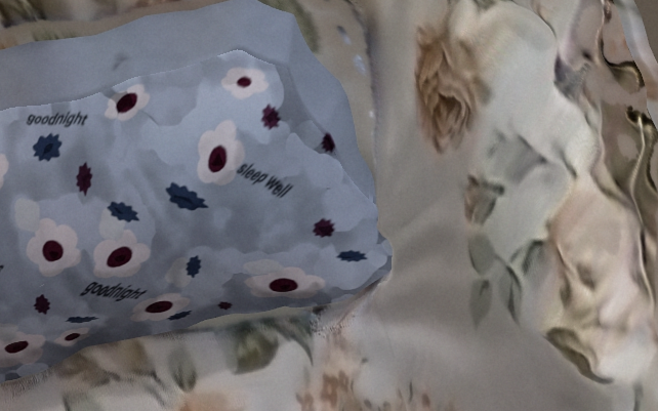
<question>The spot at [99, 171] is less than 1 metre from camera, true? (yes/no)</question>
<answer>No.</answer>
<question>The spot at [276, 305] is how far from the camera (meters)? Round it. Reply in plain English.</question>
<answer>The camera is 2.5 metres from the spot at [276, 305].</answer>
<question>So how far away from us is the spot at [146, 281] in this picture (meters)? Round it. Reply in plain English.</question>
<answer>The spot at [146, 281] sits about 2.4 metres away.</answer>
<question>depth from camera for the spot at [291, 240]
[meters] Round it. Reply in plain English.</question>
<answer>It's about 2.4 metres away.</answer>
